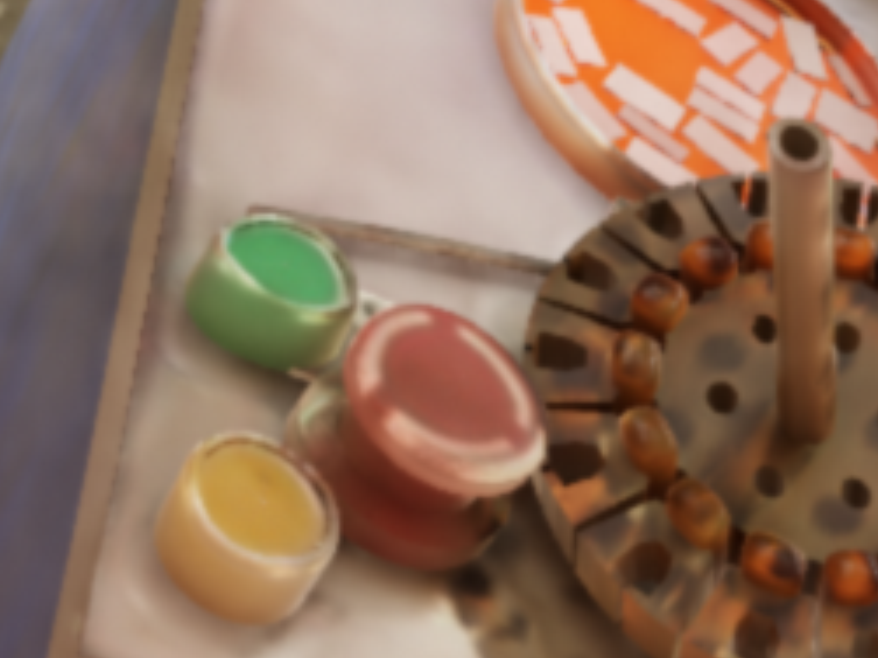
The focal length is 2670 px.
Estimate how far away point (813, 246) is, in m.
0.46
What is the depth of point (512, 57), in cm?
60.0
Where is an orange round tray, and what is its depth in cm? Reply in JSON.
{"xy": [652, 43], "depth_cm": 62.9}
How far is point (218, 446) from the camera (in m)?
0.47
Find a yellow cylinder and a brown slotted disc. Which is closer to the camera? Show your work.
Yellow cylinder: pixel (225, 519), depth: about 45.8 cm
Brown slotted disc: pixel (746, 446), depth: about 51.1 cm
Depths: 45.8 < 51.1
Closer: yellow cylinder
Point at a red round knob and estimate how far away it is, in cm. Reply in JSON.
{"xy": [442, 446], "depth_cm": 47.2}
